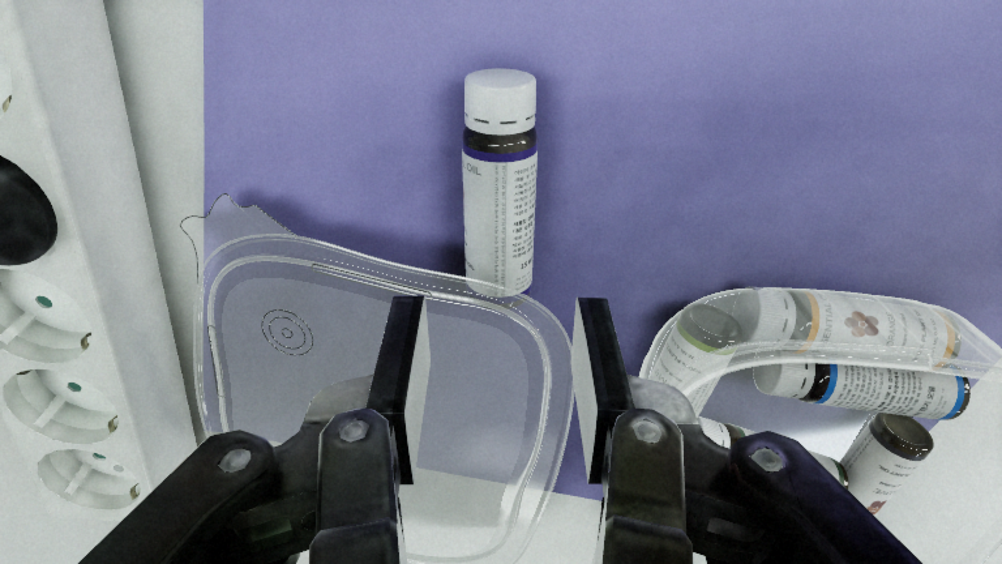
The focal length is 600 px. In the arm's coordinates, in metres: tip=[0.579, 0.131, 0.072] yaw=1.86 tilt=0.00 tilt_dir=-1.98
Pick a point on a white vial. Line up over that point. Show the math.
White vial: at (501, 244)
Where the gripper would land: (501, 220)
Error right in the image: about 0.001 m
Error up in the image: about -0.009 m
Image right, in the arm's axes = (cos(yaw), sin(yaw)) = (cos(1.86), sin(1.86)) = (-0.285, 0.958)
Image up, in the arm's axes = (-sin(yaw), cos(yaw)) = (-0.958, -0.285)
Move = error right * image right + error up * image up = 0.001 * (-0.285, 0.958) + (-0.009) * (-0.958, -0.285) = (0.008, 0.004) m
New position = tip + move = (0.579, 0.131) + (0.008, 0.004) = (0.587, 0.135) m
Length of the move = sqrt(0.008^2 + 0.004^2) = 0.009 m
Already lined up (within 0.02 m)? 0.009 < 0.02, so yes
